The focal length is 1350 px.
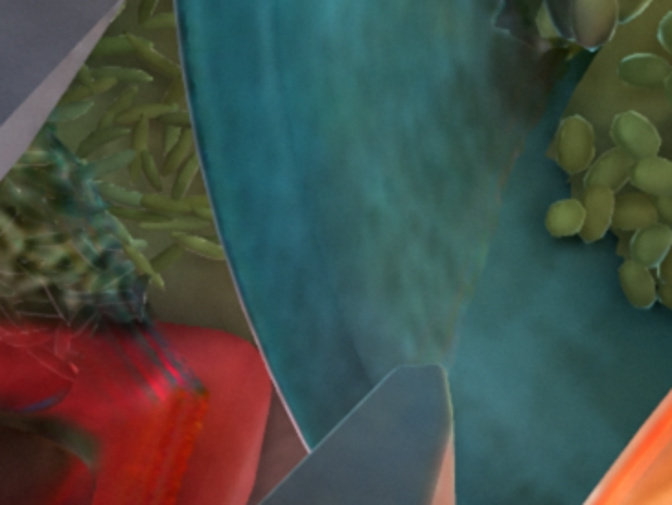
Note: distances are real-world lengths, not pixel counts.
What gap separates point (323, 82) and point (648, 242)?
12.8 centimetres

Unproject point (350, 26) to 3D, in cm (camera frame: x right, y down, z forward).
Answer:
(0.3, -3.9, 23.5)

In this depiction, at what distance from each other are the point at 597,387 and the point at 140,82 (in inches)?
24.78

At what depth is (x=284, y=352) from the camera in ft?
0.750

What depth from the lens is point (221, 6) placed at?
207 millimetres

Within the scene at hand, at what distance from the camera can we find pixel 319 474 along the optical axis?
3.35 inches

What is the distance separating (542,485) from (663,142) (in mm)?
97

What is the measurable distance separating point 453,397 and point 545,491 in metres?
0.033

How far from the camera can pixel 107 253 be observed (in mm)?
954

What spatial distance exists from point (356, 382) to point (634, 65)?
130 mm

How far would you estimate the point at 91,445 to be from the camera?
84.9 centimetres

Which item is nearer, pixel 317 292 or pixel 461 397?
pixel 317 292

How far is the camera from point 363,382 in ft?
0.764

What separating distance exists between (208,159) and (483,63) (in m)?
0.103

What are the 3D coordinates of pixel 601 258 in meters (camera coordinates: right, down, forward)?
(0.065, 0.002, 0.329)

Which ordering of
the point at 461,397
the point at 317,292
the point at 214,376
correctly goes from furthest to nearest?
the point at 214,376 > the point at 461,397 > the point at 317,292

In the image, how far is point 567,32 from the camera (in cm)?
28.2

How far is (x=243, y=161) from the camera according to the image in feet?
0.708

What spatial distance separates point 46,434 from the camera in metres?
0.853

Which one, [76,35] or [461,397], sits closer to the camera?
[461,397]

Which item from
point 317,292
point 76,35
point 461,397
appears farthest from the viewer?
point 76,35

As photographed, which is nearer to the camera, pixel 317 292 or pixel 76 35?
pixel 317 292

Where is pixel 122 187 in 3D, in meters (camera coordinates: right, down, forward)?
(-0.145, -0.044, 0.930)
